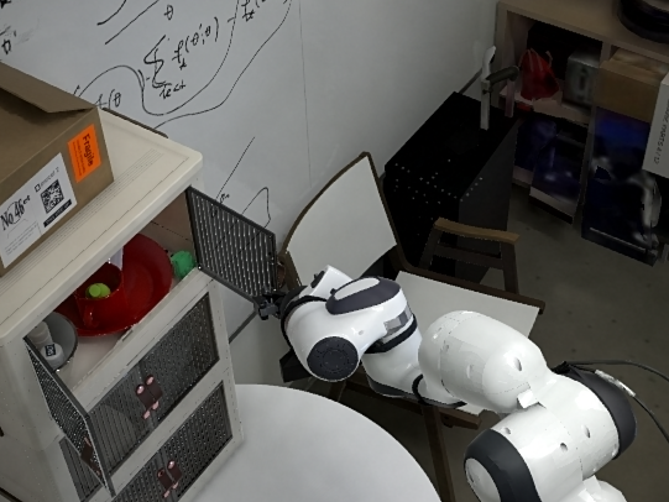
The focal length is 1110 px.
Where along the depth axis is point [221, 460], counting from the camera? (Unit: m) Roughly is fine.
2.4 m

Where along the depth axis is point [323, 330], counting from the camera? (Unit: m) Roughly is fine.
1.6 m

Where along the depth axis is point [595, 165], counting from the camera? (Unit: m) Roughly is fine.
3.6 m

